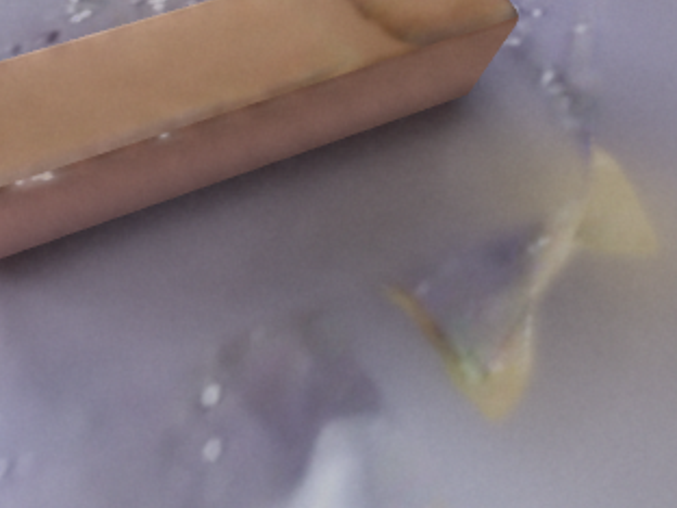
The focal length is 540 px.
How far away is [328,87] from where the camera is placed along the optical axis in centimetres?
6.0

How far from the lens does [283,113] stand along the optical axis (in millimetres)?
61

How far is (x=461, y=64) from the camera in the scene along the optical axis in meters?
0.071

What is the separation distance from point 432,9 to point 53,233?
0.178 ft

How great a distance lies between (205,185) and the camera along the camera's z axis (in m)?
0.071

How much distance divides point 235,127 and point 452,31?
0.028 metres

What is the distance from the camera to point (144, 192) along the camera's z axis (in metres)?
0.064

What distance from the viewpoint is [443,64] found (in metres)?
0.069

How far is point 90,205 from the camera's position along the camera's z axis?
0.060m

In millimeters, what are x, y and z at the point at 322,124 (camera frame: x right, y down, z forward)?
(-2, -17, 69)

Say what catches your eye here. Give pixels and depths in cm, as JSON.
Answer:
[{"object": "short rectangular tube", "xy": [294, 55], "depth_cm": 5.8}]

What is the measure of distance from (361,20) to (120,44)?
0.029 metres

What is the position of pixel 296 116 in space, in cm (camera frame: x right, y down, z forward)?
(-0.5, -1.7, 6.3)

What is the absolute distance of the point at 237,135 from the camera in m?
0.061
